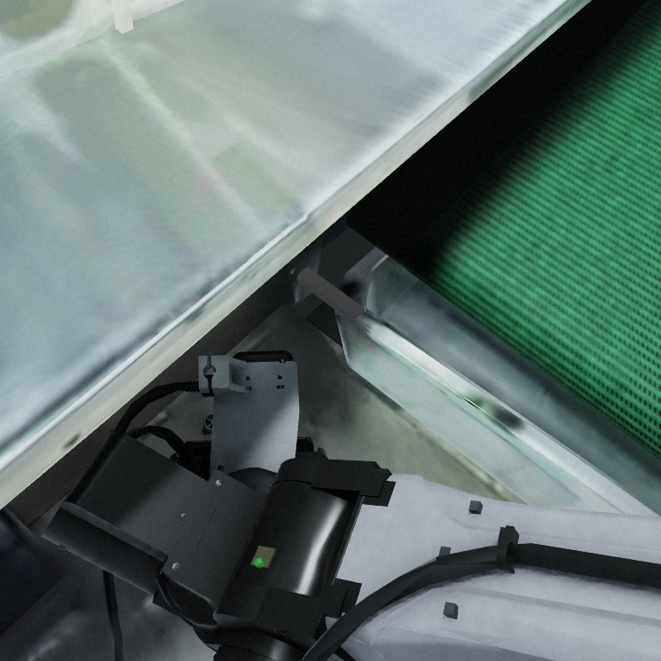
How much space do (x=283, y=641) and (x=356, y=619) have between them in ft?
0.15

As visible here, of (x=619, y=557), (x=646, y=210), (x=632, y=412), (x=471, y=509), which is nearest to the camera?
(x=619, y=557)

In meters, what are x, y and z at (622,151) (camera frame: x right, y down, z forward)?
(0.241, -0.148, 0.518)

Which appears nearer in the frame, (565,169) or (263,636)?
(263,636)

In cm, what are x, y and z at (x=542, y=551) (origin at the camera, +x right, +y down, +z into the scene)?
(6.0, 6.2, 17.7)

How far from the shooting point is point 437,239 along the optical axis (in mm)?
503

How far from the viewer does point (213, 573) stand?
27.1 cm

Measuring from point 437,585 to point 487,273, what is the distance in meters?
0.33

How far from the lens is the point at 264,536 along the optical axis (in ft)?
0.80

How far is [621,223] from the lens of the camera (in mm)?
494

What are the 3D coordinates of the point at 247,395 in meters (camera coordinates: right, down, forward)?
(-0.051, 0.040, 0.386)

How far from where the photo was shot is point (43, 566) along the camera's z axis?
463 millimetres

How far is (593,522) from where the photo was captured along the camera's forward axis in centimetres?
18.4

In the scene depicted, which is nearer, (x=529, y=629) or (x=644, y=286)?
(x=529, y=629)

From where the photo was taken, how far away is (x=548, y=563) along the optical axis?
175 mm

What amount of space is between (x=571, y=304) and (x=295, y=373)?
0.22 m

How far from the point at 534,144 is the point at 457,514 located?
1.336 feet

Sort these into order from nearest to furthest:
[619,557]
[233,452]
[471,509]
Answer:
[619,557] < [471,509] < [233,452]

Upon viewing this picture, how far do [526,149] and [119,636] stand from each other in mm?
462

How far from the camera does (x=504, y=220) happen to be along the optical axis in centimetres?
50.3

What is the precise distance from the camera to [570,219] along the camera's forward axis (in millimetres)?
499

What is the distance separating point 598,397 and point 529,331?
69 mm

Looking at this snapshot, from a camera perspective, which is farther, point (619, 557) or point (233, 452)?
point (233, 452)
